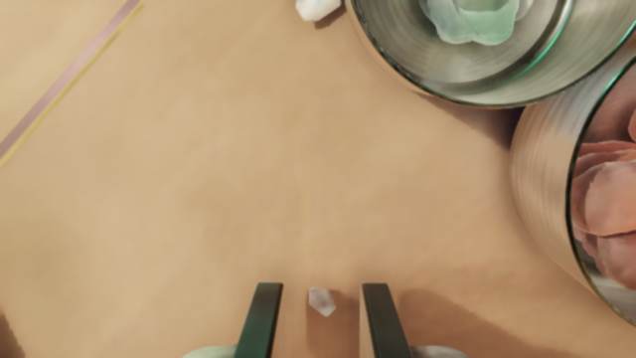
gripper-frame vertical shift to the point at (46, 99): 56 millimeters up.
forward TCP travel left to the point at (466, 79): 11 millimeters.
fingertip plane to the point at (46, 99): 12 millimeters.
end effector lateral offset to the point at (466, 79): 37 millimeters right.
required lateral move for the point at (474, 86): Right.
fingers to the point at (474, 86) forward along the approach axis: 11 millimeters.
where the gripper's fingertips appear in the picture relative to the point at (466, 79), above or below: Below.
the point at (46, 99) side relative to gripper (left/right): Left.
